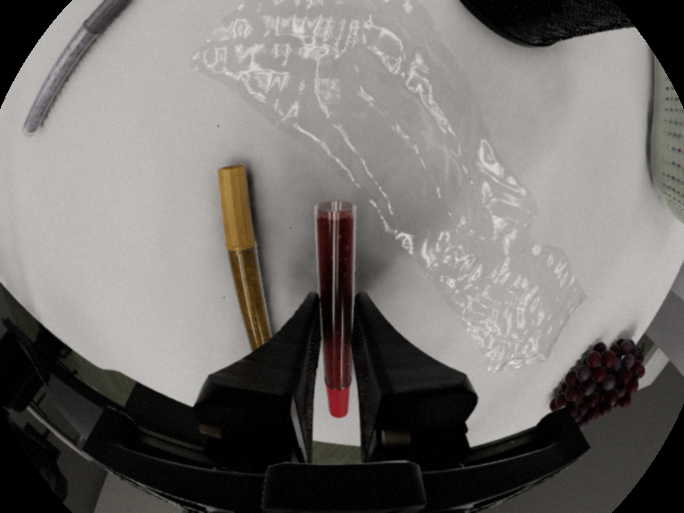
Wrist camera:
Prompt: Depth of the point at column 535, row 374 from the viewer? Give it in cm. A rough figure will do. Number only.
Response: 20

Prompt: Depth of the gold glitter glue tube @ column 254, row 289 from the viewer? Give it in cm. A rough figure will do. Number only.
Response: 12

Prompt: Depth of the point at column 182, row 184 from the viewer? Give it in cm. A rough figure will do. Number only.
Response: 11

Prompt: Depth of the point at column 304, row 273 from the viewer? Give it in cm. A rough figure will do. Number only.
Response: 13

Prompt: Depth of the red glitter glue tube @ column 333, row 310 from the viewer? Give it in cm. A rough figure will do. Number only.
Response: 10

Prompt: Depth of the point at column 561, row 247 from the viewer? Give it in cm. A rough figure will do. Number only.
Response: 13

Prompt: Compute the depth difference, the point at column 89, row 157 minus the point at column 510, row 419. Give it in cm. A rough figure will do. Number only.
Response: -15

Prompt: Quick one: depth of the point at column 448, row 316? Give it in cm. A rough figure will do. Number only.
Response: 15

